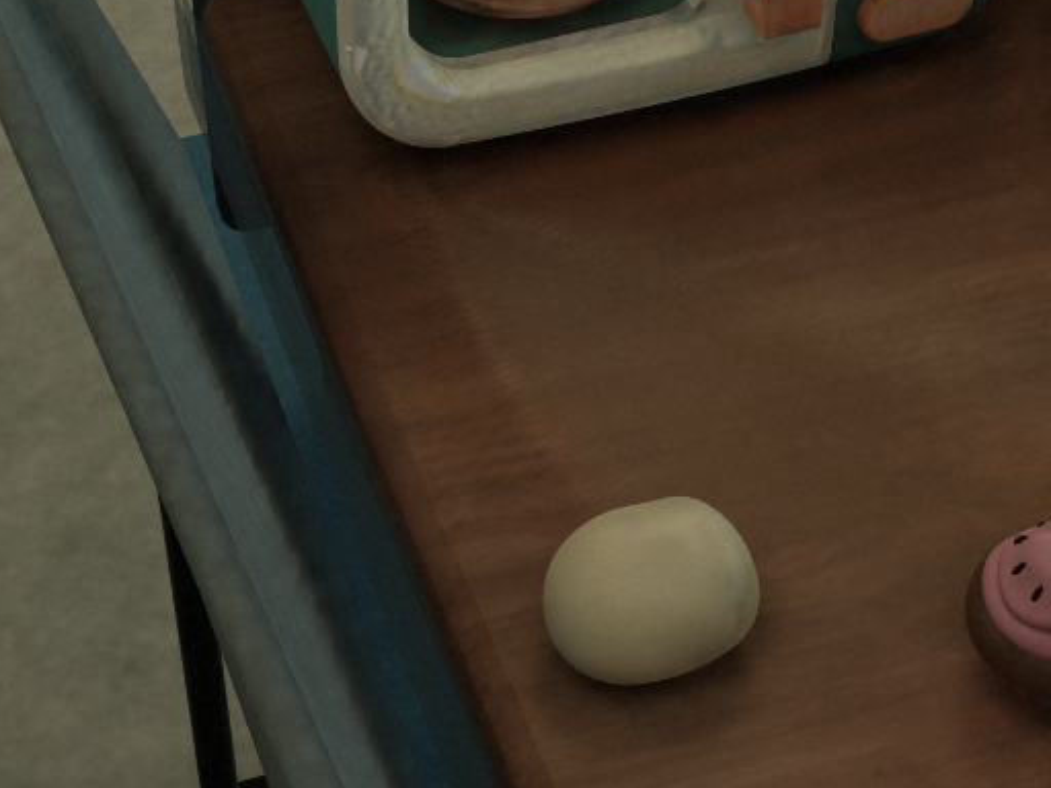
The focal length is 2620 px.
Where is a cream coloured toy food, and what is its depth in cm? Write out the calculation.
Position in the image: (680, 579)
Edge pixels: (544, 618), (752, 566)
Span in pixels = sqrt((752 - 544)^2 + (618 - 566)^2) = 214 px
True span: about 5.3 cm
Distance = focal length * true span / span in pixels = 2620 * 5.3 / 214 = 64.9 cm
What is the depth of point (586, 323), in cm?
75.3
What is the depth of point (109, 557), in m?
1.577
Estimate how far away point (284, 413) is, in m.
0.999
